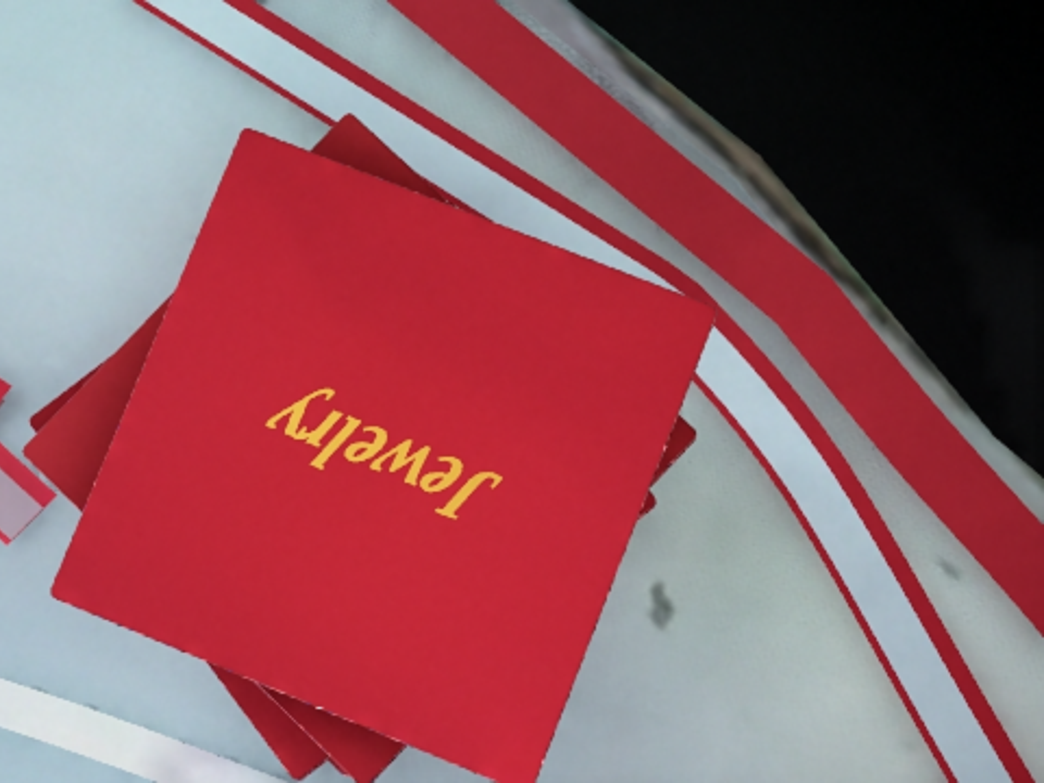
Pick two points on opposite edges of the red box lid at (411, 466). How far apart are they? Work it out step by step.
Physical size ~ 8.9 cm
Opposite edges: (145, 360), (625, 552)
Size in the image = sqrt((625 - 145)**2 + (552 - 360)**2) = 517 px
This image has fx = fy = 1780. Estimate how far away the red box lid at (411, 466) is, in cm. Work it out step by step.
Distance from the camera = focal length * physical size / size in the image = 1780 * 8.9 / 517 = 30.6 cm
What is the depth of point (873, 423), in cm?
38.7
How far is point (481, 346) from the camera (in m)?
0.31
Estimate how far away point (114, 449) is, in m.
0.31
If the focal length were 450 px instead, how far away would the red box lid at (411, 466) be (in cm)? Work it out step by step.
Distance from the camera = focal length * physical size / size in the image = 450 * 8.9 / 517 = 7.7 cm
